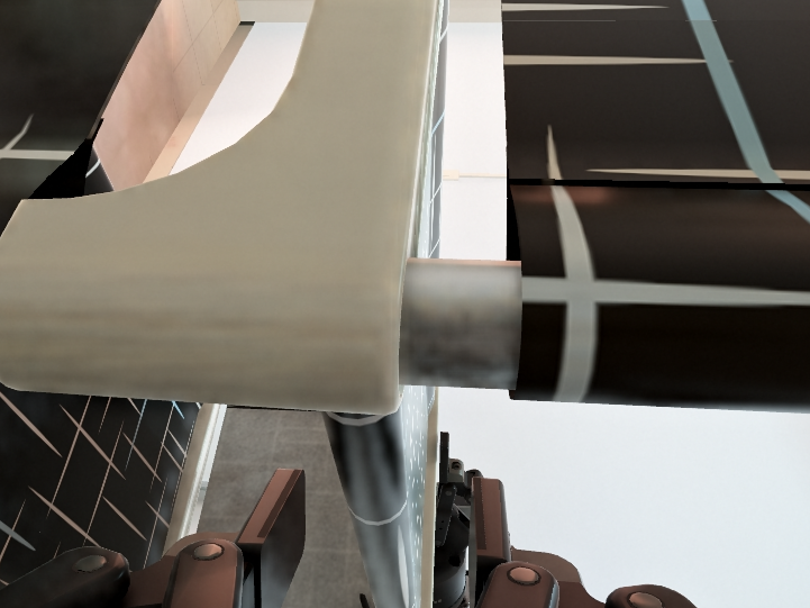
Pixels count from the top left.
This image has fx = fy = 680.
| jaw alignment to the surface at column 16, row 532 | 18 cm left and 8 cm down |
| fingertip-to-surface at column 445, row 484 distance | 38 cm |
| sideways alignment to the surface at column 47, row 401 | 18 cm left |
| forward gap from the jaw tips along the approach axis to the surface at column 47, row 401 | 15 cm |
| the surface at column 16, row 532 z distance from camera | 31 cm |
